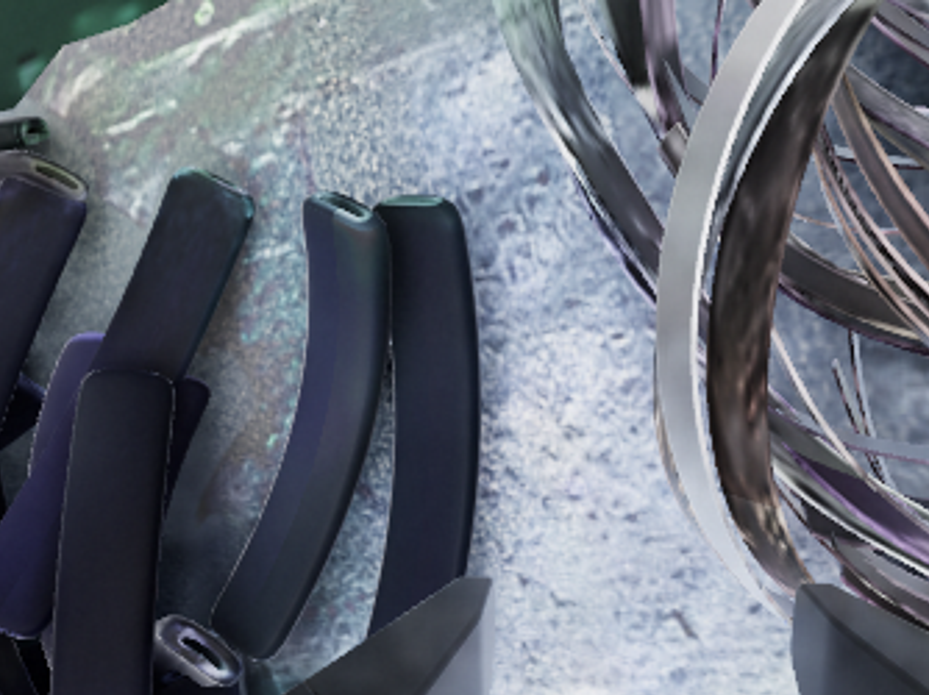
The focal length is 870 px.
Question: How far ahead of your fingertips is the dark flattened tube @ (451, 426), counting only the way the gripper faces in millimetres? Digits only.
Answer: 128

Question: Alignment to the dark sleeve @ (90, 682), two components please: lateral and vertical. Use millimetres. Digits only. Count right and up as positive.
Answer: (-140, -81)

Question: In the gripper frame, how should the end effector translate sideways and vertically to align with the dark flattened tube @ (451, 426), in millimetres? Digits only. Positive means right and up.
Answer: (-42, -14)

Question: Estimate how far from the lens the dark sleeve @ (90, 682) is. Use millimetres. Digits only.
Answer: 236

